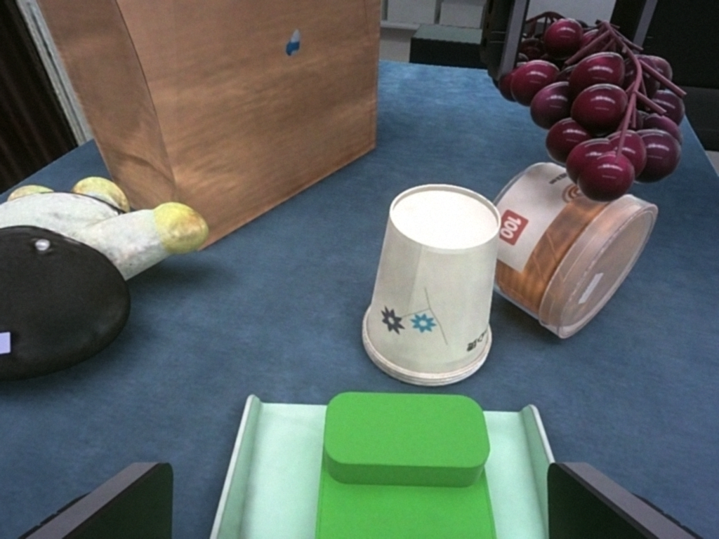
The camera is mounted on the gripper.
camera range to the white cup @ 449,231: 20 cm.
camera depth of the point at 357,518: 15 cm.
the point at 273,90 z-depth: 31 cm.
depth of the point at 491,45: 21 cm.
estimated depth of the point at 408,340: 22 cm.
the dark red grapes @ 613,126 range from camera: 16 cm.
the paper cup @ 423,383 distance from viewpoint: 24 cm.
